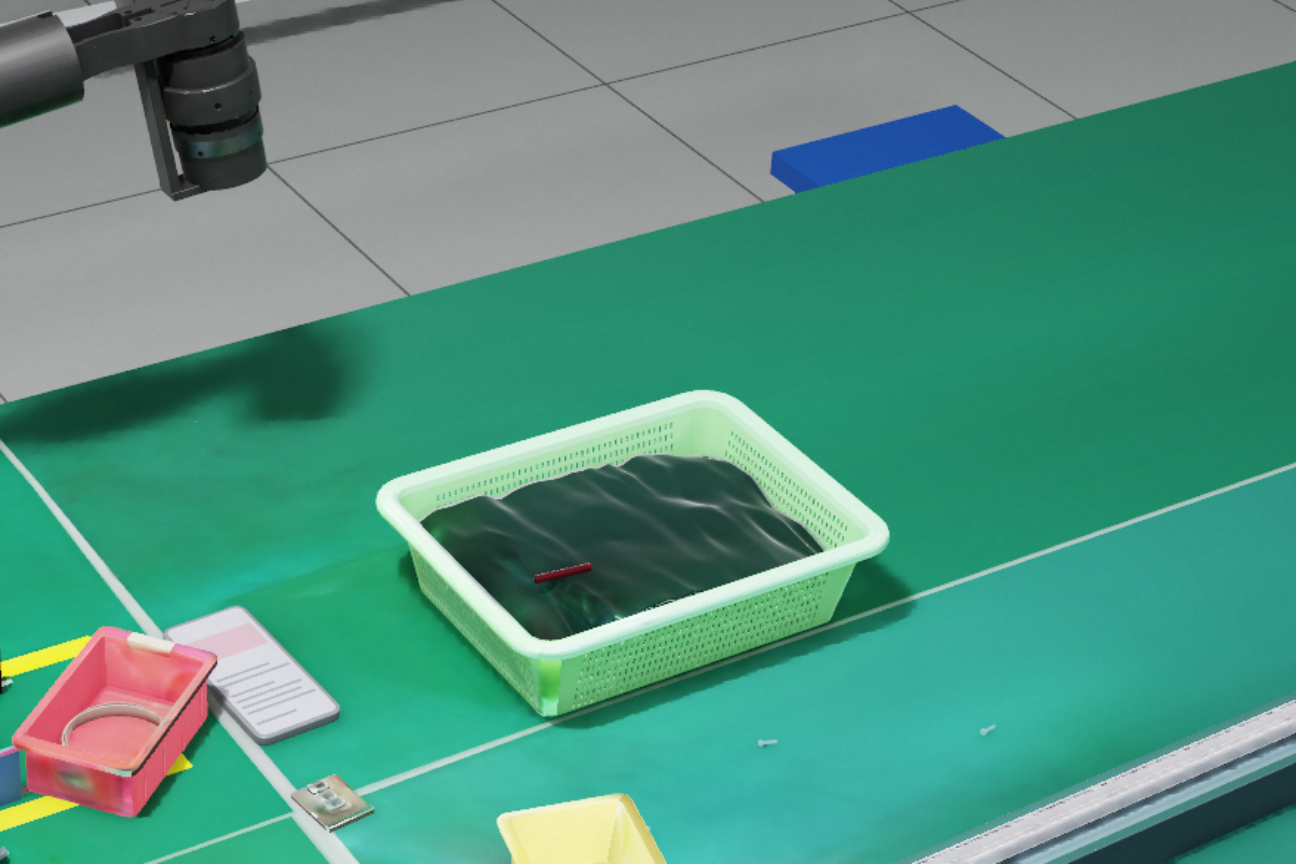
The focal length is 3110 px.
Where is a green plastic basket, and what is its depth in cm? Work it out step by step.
Location: (509, 650)
Edge pixels: (439, 609), (831, 478)
Size in pixels = sqrt((831 - 439)**2 + (609 - 478)**2) = 413 px
True size ~ 32.9 cm
Distance from the camera = focal length * true size / size in pixels = 3110 * 32.9 / 413 = 247.7 cm
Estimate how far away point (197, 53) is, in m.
2.33
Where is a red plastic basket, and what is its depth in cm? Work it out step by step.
Location: (132, 752)
Edge pixels: (59, 676), (175, 760)
Size in pixels = sqrt((175 - 59)**2 + (760 - 676)**2) = 143 px
True size ~ 10.4 cm
Distance from the camera = focal length * true size / size in pixels = 3110 * 10.4 / 143 = 226.2 cm
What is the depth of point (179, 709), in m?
2.23
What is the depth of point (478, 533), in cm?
240.4
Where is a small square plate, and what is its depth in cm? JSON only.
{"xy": [324, 796], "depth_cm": 223.5}
